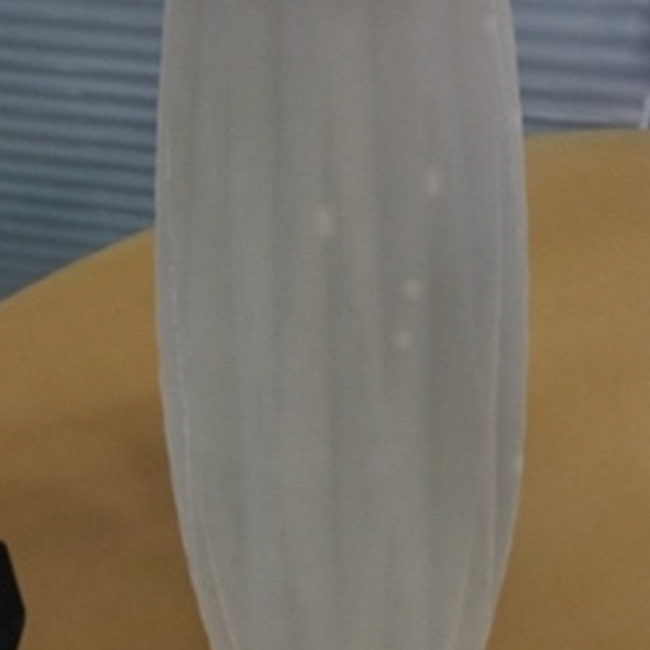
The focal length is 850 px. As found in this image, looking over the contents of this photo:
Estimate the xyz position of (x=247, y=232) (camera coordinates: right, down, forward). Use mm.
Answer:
(-11, -13, 121)

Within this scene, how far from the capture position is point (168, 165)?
13.0 cm

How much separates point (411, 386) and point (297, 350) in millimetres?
19

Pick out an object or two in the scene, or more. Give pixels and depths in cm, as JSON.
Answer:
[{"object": "white ribbed vase", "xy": [305, 141], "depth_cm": 11.3}]

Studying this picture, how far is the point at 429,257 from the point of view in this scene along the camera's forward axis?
0.12m

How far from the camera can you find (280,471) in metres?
0.14

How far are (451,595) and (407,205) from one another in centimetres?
8.1

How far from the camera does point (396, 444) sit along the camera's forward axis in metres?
0.13

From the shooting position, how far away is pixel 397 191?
116 mm

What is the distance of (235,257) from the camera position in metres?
0.12

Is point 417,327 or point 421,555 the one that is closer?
point 417,327

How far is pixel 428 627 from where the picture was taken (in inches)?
6.38

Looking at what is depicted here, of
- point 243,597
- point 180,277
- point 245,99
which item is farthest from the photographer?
point 243,597

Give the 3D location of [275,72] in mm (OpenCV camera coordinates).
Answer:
(-6, -32, 112)

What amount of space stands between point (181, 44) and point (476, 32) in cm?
4.0

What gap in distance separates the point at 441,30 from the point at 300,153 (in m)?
0.02

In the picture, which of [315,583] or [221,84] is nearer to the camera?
[221,84]

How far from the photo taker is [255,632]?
0.541 ft
